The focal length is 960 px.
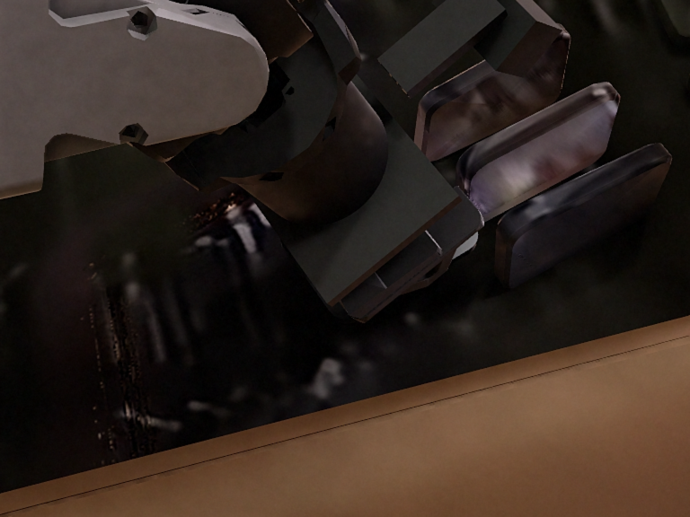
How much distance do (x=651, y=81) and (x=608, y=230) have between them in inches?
4.06

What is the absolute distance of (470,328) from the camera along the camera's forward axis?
0.480m

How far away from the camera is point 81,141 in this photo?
0.246 metres

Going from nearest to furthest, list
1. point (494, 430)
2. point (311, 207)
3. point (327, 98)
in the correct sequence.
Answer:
1. point (494, 430)
2. point (327, 98)
3. point (311, 207)

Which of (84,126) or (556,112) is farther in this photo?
(556,112)

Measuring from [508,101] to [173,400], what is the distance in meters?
0.229

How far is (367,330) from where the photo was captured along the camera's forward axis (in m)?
0.484

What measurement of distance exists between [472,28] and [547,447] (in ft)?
0.575

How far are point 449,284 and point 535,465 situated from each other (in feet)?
0.783

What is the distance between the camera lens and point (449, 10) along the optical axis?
369 millimetres

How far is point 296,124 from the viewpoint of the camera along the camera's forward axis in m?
0.319

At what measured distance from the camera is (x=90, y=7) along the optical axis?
22.7cm

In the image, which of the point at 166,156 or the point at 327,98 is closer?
the point at 166,156

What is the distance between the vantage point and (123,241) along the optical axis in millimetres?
518

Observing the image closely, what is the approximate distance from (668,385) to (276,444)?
0.338 ft

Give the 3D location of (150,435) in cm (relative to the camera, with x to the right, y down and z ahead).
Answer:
(-9.5, 8.6, 46.9)

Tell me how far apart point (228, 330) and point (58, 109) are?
267 mm

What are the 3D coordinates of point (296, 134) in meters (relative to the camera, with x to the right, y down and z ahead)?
(-0.016, -0.041, 0.318)

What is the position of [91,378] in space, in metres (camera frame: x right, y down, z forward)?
(-0.128, 0.060, 0.485)

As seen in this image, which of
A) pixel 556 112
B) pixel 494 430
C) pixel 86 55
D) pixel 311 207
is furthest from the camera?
pixel 556 112

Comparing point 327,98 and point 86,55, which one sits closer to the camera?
point 86,55

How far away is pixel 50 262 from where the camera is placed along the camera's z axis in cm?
51.7

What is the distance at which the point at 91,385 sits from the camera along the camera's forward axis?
0.484 m
